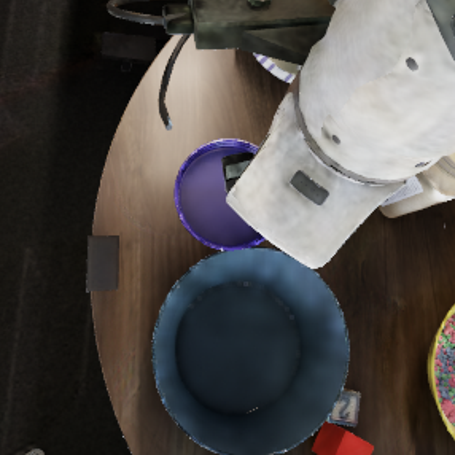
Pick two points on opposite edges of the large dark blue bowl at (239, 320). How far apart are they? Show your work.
Physical span ≈ 17.4 cm
Opposite edges: (151, 350), (349, 350)
Span in pixels = 349 - 151 = 198 px
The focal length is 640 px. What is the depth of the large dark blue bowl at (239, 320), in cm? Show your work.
Depth = focal length × physical span / span in pixels = 640 × 17.4 / 198 = 56.2 cm
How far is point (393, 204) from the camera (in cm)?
64.3
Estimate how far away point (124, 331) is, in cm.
59.3
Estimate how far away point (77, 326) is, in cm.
157.6
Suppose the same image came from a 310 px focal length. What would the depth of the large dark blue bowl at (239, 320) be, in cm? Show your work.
Depth = focal length × physical span / span in pixels = 310 × 17.4 / 198 = 27.2 cm
